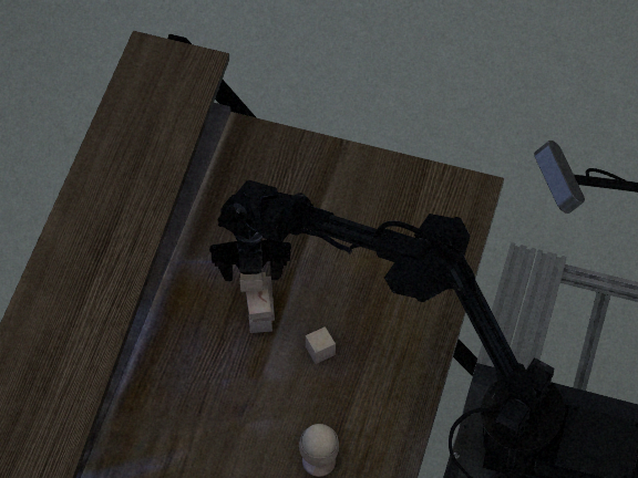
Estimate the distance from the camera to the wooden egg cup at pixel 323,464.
7.5 ft
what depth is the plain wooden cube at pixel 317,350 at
7.8 ft
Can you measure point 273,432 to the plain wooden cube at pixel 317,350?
0.4 ft
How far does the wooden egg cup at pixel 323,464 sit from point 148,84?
1.9 ft
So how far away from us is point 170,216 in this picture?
7.8 ft
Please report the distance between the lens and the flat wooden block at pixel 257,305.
7.8 ft
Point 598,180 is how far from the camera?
7.1 ft
